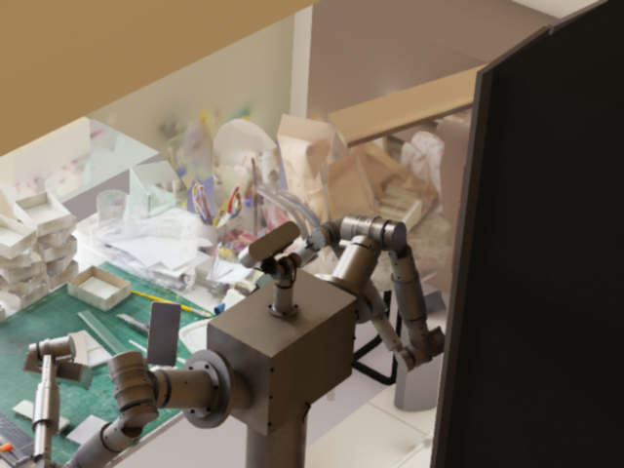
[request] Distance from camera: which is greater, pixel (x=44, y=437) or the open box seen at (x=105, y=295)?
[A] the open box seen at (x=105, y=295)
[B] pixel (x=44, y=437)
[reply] A
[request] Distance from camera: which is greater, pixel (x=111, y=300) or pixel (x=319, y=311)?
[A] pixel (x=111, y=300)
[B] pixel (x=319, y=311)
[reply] A
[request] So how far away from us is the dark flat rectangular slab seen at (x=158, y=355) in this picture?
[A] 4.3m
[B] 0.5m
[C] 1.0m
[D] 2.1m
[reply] A
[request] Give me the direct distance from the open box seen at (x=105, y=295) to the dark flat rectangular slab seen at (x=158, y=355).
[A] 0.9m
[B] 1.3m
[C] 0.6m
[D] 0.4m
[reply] D
